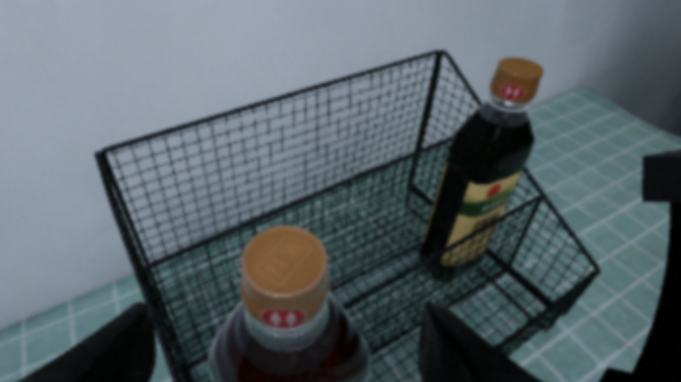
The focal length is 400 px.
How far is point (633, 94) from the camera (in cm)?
106.1
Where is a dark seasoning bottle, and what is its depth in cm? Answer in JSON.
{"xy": [491, 136], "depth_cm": 32.2}
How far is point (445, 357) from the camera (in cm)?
10.1
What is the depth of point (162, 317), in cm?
30.3
